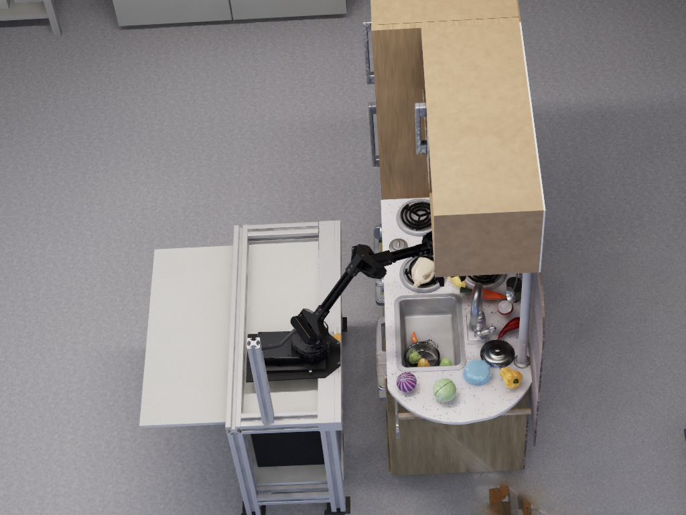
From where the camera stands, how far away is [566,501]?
4226 millimetres

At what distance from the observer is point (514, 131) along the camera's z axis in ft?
11.384

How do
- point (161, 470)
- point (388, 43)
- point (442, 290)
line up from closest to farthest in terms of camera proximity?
point (388, 43) < point (442, 290) < point (161, 470)

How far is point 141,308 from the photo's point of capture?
4.759m

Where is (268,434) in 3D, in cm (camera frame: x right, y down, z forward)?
(-20.8, 49.8, 398.5)

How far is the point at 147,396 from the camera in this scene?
3892 mm

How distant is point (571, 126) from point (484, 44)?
1.555 metres

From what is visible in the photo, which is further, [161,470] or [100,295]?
[100,295]

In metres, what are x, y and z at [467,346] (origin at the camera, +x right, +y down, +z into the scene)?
(0.346, 0.246, 3.921)

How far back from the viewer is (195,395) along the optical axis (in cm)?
388.5

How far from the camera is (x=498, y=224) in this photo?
3354 millimetres

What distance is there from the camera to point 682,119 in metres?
5.132

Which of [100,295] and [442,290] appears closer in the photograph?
[442,290]

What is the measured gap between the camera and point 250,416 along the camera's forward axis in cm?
378.4

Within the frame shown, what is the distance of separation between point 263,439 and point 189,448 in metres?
0.491

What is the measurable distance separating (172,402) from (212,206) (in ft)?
4.191

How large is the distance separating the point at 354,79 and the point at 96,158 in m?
1.011
